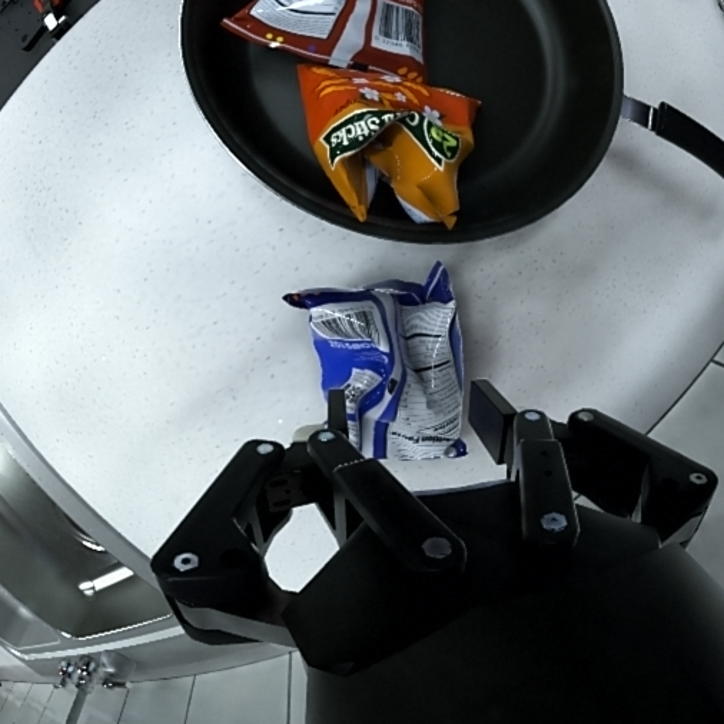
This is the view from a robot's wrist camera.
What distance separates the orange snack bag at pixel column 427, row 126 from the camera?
Approximately 0.156 m.
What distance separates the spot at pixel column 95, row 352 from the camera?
Approximately 0.259 m.
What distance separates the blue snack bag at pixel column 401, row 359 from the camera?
Approximately 0.222 m.
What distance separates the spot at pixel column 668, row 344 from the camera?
Approximately 0.306 m.
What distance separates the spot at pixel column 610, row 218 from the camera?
Approximately 0.257 m.
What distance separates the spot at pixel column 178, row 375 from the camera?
Approximately 0.270 m.
